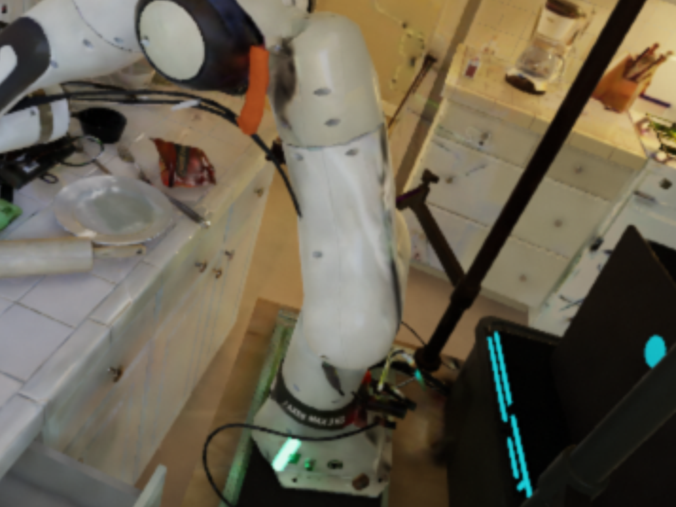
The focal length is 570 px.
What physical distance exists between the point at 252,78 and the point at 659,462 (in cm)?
53.8

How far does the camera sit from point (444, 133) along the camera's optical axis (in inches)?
89.80

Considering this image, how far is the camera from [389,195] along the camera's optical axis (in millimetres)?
593

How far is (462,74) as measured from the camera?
2268 mm

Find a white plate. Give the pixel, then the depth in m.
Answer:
(124, 212), 1.056 m

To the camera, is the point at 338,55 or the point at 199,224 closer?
the point at 338,55

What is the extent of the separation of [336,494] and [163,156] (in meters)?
0.736

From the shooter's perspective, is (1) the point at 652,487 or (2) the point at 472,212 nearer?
(1) the point at 652,487

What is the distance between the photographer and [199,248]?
1197mm

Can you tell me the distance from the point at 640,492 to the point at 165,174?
96.3 centimetres

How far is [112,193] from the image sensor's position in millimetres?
1087

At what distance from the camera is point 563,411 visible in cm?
79.8

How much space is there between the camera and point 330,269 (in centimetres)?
58.7

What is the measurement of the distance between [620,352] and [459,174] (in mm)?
1744

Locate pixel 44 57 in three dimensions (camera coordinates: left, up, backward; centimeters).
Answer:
(31.1, 20.8, -58.3)

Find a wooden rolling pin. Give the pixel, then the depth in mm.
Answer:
(35,256), 858 mm

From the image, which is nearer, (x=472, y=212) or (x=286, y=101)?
(x=286, y=101)

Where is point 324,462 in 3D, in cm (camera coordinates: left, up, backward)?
(2.0, -29.7, -81.6)

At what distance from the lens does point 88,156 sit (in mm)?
1158
